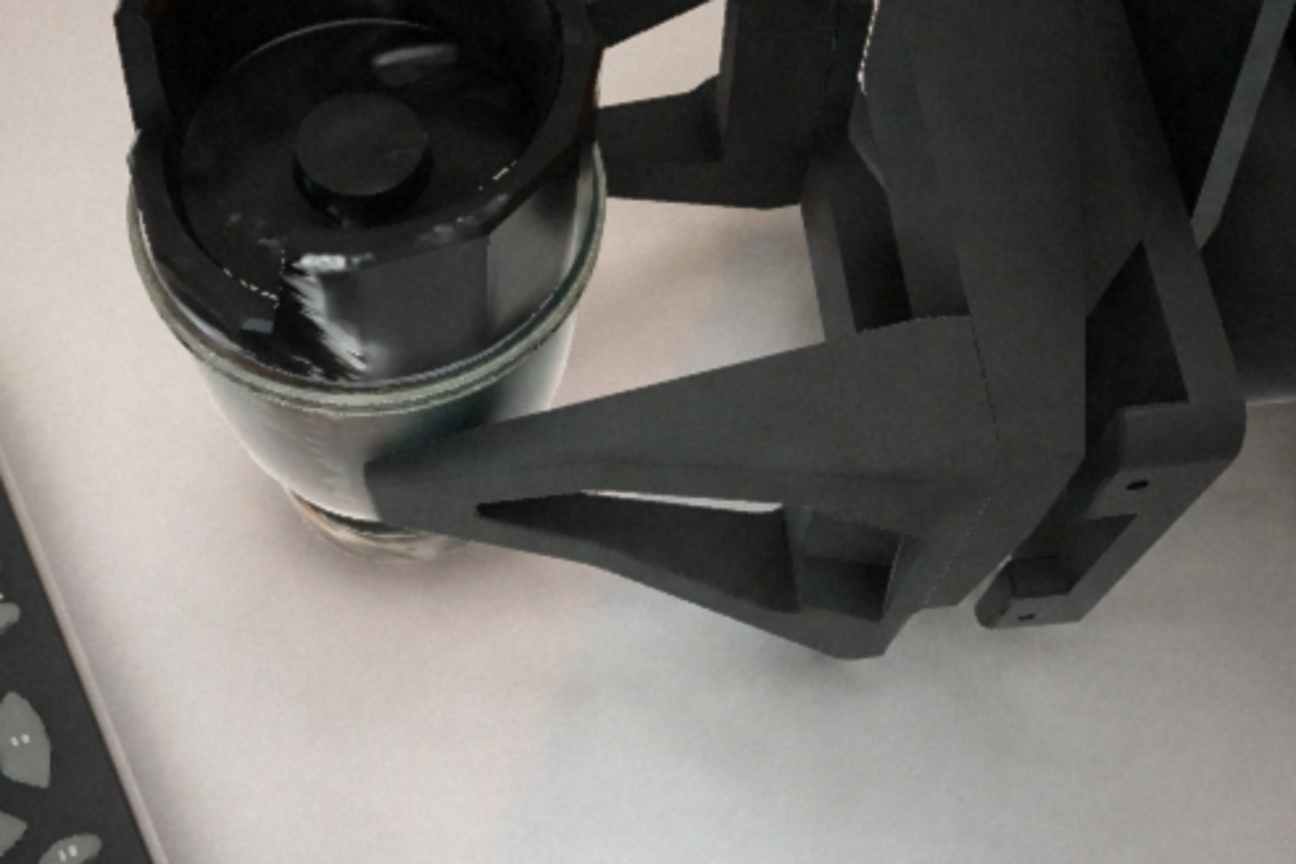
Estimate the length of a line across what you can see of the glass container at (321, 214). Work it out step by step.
Physical size ≈ 6.1 cm
Endpoints: (127, 214), (605, 214)
Size in the image = 605 - 127 = 478 px
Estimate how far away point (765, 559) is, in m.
0.200
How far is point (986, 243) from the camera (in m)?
0.157
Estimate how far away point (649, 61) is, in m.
0.280
